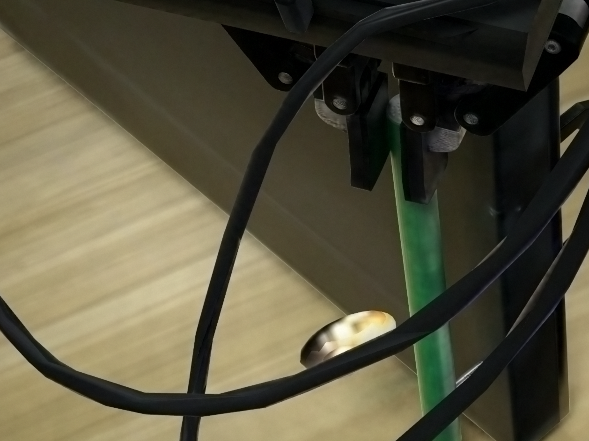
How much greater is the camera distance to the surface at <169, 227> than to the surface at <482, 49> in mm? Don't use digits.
four hundred eighty millimetres
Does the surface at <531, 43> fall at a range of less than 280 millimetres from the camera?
no
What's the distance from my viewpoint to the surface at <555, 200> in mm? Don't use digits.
four hundred ninety-one millimetres
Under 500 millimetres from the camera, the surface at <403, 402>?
no
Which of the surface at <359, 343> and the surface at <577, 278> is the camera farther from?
the surface at <577, 278>
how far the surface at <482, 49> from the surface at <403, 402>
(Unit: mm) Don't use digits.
four hundred twenty-seven millimetres
